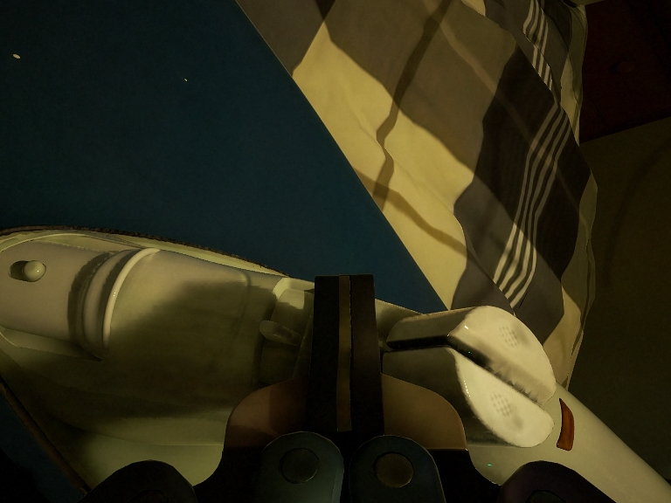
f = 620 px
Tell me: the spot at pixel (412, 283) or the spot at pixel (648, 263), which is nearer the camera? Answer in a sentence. The spot at pixel (412, 283) is nearer the lens.
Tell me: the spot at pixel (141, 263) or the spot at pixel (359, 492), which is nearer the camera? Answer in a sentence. The spot at pixel (359, 492) is nearer the lens.
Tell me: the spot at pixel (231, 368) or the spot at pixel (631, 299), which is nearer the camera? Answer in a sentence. The spot at pixel (231, 368) is nearer the lens.
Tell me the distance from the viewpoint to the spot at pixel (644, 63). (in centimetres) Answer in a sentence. The depth is 171.5 cm.
